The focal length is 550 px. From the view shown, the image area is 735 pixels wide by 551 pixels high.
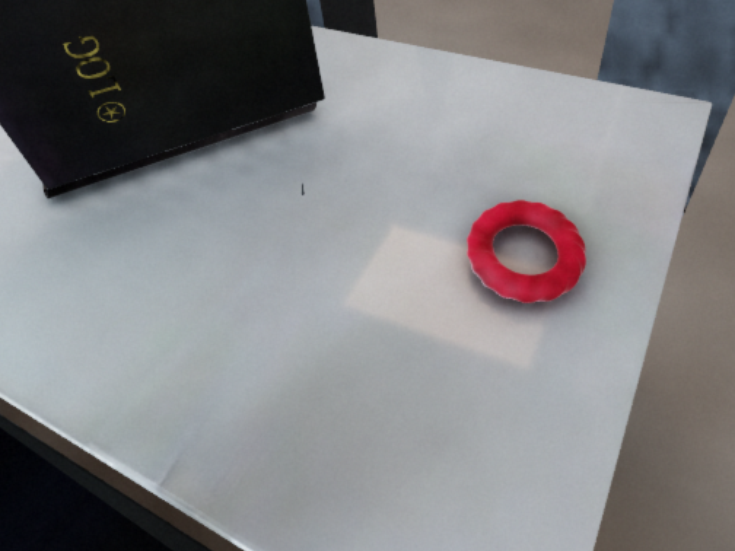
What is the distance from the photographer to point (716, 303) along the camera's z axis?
1163 mm

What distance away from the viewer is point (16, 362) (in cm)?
34.9

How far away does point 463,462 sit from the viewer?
273 millimetres

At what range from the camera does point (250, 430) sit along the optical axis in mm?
300

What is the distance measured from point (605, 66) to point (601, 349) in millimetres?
418

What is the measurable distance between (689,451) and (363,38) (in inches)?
35.90

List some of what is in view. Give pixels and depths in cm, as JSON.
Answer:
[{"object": "black folder", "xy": [206, 29], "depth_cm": 38.9}, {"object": "red ring", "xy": [525, 283], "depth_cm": 31.8}]

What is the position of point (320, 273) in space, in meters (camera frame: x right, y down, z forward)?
(-0.030, -0.002, 0.366)

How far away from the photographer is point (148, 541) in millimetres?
292

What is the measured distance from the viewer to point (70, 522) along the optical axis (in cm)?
24.1

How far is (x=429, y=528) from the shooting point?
10.08 inches

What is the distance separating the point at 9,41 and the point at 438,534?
1.226ft

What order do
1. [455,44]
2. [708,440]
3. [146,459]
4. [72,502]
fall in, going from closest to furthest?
[72,502]
[146,459]
[708,440]
[455,44]

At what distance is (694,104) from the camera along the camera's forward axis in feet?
1.438

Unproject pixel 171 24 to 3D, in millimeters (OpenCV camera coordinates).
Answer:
(-131, -170, 378)

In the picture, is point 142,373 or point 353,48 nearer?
point 142,373

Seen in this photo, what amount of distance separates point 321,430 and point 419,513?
6.6 centimetres

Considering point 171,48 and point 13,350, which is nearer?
point 13,350
